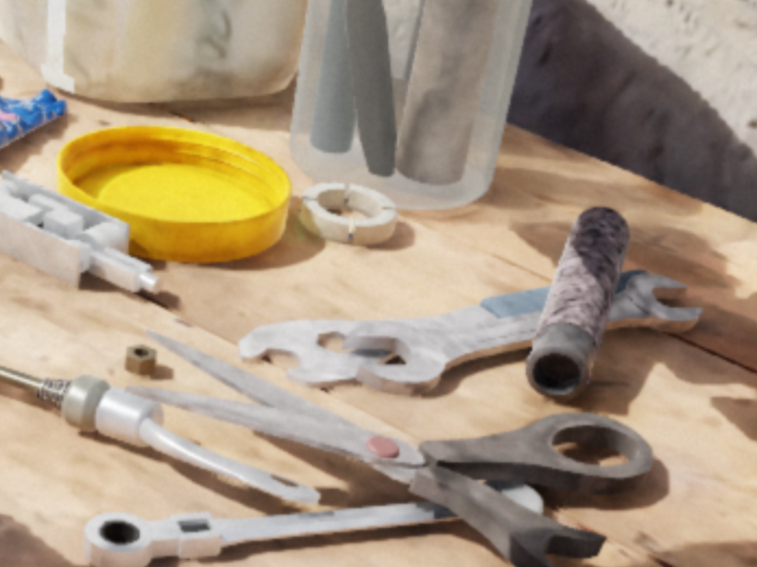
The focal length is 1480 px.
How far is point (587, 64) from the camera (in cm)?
81.6
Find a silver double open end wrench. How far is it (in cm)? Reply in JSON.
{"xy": [376, 334], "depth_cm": 51.1}
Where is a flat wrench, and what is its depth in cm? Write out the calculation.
Location: (267, 339)
Edges: (237, 354), (397, 354)
Size in pixels = 397 - 237 = 160 px
True size: about 5.7 cm
Depth = focal length * true size / size in pixels = 1480 * 5.7 / 160 = 52.7 cm
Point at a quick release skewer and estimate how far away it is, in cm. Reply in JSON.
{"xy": [83, 397], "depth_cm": 43.8}
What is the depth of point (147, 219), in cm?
53.9
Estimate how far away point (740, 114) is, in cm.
77.8
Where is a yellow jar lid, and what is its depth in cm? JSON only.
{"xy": [210, 203], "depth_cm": 59.4}
